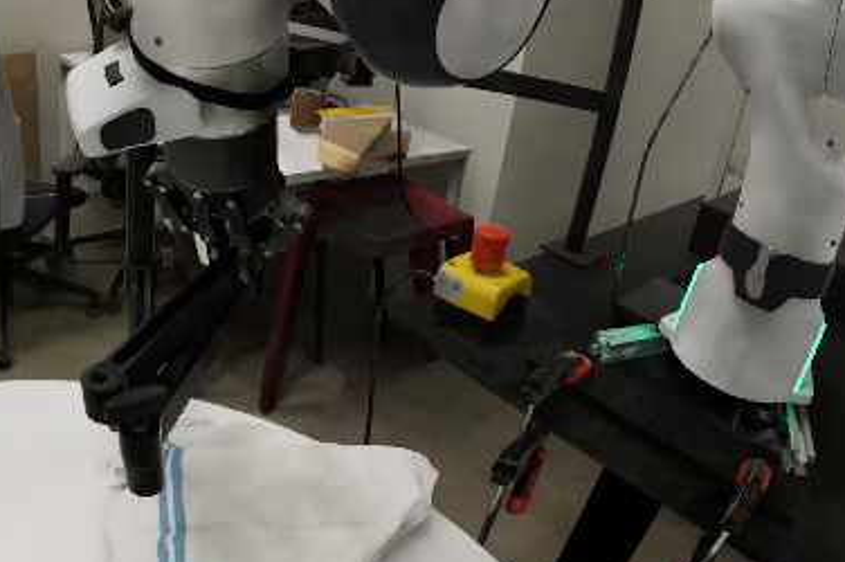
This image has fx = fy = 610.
- Can I get the width of the yellow emergency stop box at (x=502, y=304)?
1) 0.069 m
2) 0.151 m
- 1
- Guess how far the white towel at (x=214, y=533) is from the lens.
1) 0.455 m
2) 0.047 m
3) 0.213 m
4) 0.100 m
- 1
- Estimate how far the yellow emergency stop box at (x=502, y=304) lies from the white towel at (x=214, y=533) in the physical scene.
1) 0.347 m
2) 0.078 m
3) 0.128 m
4) 0.211 m
- 1
